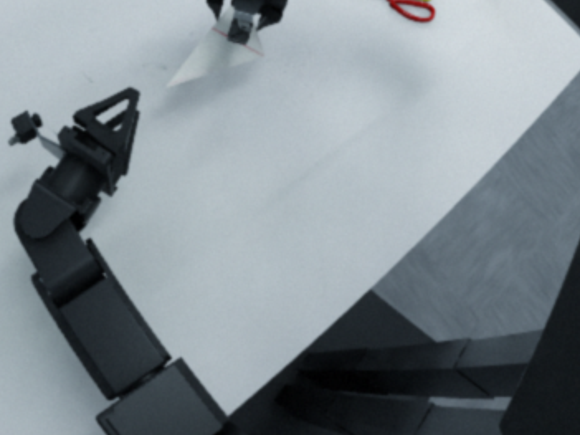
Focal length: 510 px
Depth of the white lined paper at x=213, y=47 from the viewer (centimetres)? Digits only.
67
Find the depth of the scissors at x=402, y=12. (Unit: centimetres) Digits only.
87
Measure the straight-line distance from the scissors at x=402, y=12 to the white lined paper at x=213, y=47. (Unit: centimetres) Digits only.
40
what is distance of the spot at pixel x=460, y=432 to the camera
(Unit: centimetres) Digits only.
46
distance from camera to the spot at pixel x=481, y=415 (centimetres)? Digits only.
45
